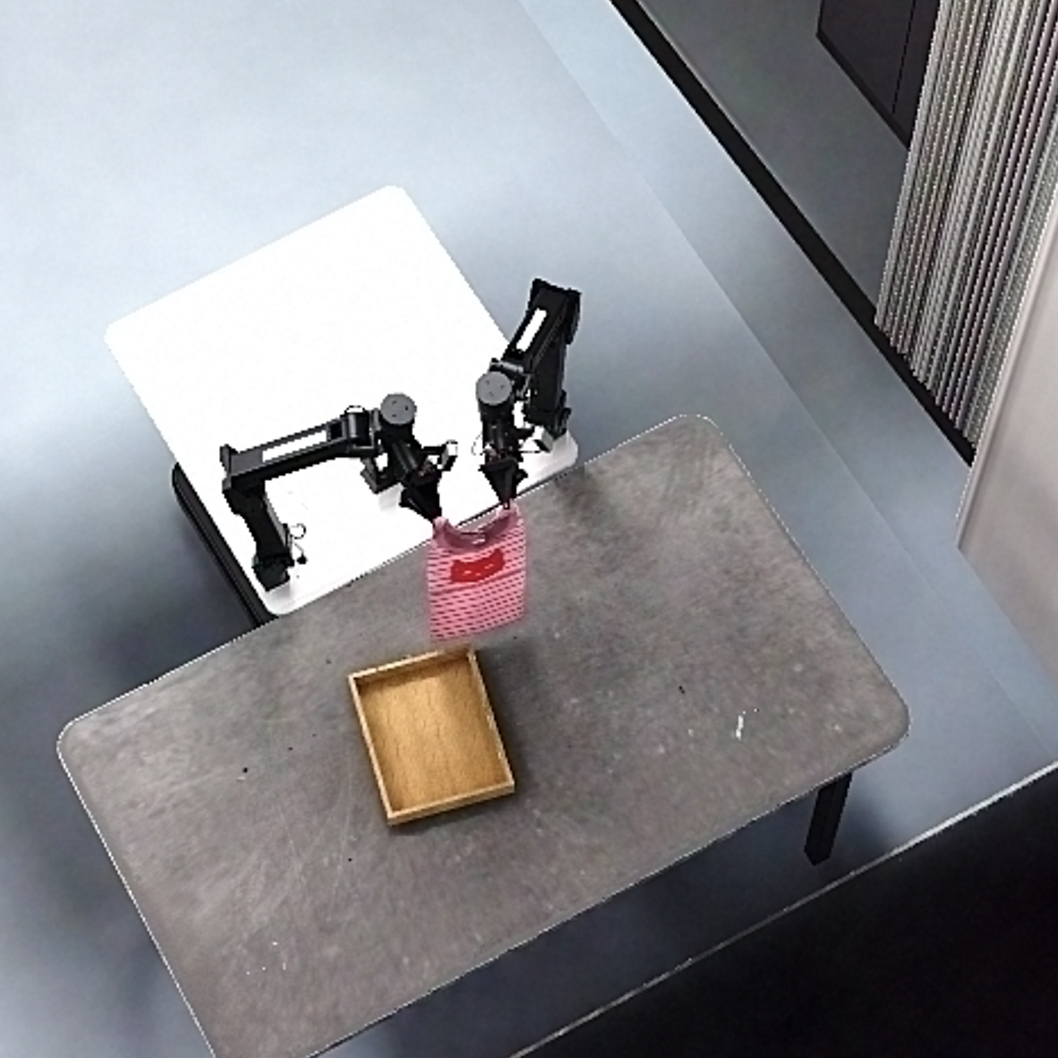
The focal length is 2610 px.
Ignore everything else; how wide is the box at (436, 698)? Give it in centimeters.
To fit around the box at (436, 698), the fingers should spread 23 cm.
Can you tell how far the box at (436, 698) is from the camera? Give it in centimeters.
The camera is separated from the box at (436, 698) by 475 cm.
